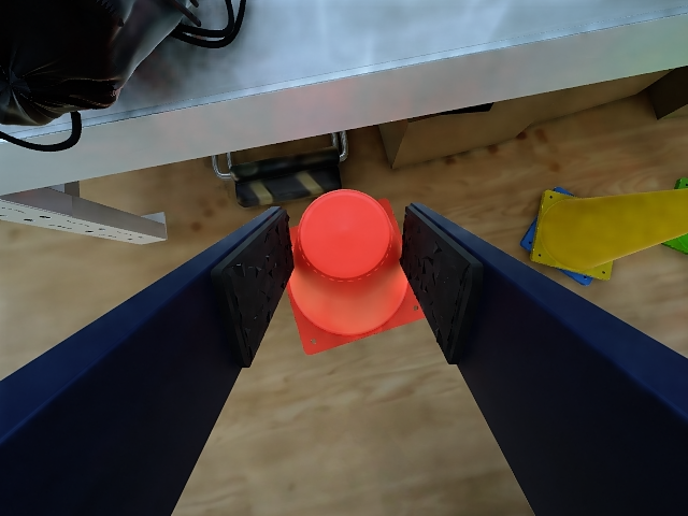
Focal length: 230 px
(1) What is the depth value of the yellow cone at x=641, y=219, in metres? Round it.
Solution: It's about 0.28 m away.
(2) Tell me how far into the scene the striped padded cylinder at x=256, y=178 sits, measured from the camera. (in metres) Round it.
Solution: Maybe 0.38 m.
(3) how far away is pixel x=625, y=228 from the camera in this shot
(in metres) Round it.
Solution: It's 0.29 m away.
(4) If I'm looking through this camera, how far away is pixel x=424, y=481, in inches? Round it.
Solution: Roughly 14 in from the viewpoint.
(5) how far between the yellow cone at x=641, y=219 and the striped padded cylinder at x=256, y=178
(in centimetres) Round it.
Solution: 53 cm or so.
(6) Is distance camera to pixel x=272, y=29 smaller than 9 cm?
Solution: Nope
